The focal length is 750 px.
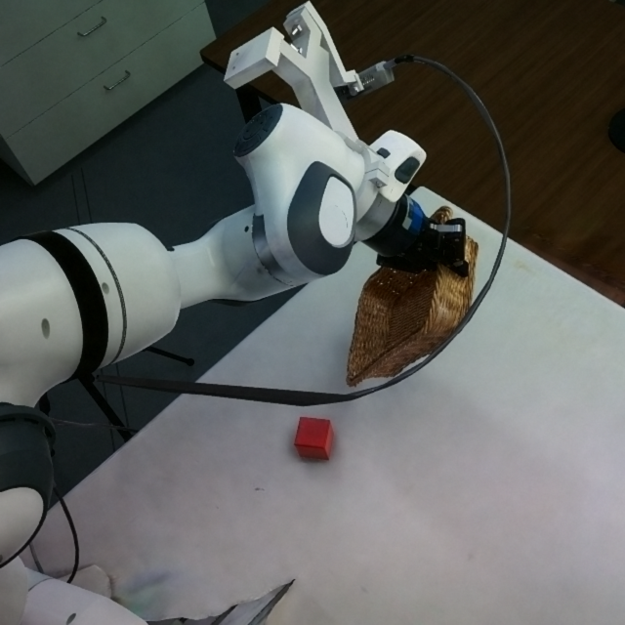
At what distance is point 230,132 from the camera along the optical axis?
2.785m

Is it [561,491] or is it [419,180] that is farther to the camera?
[419,180]

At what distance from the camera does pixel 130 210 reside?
2.644 metres

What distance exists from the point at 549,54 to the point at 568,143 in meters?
0.280

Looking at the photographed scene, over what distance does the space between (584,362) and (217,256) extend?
2.360ft

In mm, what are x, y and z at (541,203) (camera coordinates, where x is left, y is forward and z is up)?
(-443, 1458, 211)

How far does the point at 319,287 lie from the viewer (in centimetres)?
139.7

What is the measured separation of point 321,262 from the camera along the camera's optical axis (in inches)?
28.55

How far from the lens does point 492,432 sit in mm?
1188

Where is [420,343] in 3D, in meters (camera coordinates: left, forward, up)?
(-0.142, 0.991, -0.040)

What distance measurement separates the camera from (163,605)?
108.3 cm

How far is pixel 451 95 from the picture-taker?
65.49 inches

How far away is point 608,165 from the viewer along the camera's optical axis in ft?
4.866

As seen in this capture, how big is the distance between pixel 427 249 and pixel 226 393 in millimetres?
376

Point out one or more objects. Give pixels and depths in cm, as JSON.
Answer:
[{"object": "red cube", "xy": [309, 431], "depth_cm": 118.3}]

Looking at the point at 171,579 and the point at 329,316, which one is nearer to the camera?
the point at 171,579

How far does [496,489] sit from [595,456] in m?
0.158

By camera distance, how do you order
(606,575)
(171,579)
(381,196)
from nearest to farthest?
(381,196) → (606,575) → (171,579)
